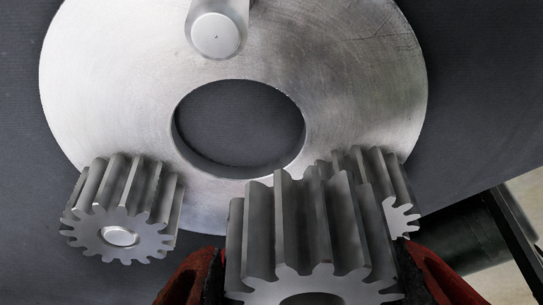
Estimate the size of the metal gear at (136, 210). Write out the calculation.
Physical size ≈ 4.1 cm
Edges: (69, 198), (180, 218)
Size in the image = sqrt((180 - 69)^2 + (218 - 198)^2) = 113 px
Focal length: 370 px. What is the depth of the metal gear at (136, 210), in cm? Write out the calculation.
Distance from the camera = focal length * physical size / size in the image = 370 * 4.1 / 113 = 13.4 cm
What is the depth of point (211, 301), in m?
0.08
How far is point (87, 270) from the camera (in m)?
0.22
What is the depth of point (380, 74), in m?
0.12
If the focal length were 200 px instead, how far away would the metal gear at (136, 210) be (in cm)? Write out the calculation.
Distance from the camera = focal length * physical size / size in the image = 200 * 4.1 / 113 = 7.3 cm
